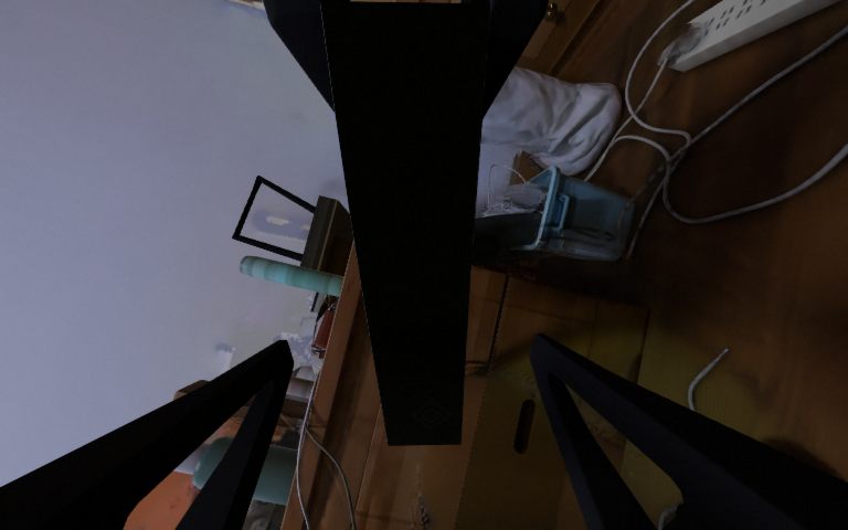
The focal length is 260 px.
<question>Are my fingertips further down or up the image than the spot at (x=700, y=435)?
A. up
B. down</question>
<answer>A.</answer>
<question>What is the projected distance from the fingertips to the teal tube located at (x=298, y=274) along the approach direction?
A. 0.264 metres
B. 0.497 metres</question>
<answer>A.</answer>
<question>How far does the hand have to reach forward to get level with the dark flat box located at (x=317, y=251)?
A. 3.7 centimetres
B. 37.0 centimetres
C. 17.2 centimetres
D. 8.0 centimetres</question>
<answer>B.</answer>
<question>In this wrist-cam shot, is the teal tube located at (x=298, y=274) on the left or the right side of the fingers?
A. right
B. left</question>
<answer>B.</answer>
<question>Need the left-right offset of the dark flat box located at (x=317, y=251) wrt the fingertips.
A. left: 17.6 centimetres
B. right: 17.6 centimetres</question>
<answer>A.</answer>
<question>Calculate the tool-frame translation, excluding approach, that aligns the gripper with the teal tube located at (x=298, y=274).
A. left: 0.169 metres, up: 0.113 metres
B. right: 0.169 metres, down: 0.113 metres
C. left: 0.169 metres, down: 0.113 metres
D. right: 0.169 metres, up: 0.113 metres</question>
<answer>C.</answer>
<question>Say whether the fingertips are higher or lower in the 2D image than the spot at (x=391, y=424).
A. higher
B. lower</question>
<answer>A.</answer>
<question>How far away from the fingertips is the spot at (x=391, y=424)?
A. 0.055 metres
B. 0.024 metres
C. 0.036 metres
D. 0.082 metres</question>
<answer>D.</answer>
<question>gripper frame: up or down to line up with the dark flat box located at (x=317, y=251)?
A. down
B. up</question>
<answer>A.</answer>
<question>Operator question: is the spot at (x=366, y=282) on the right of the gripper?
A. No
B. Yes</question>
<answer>A.</answer>
